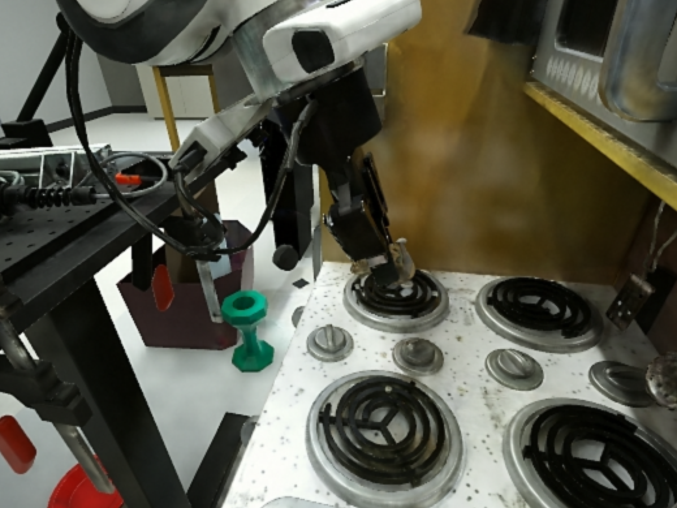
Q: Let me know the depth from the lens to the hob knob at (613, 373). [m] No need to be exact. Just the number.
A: 0.38
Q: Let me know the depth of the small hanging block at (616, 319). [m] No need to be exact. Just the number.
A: 0.39
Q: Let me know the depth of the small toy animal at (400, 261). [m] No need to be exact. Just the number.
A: 0.36
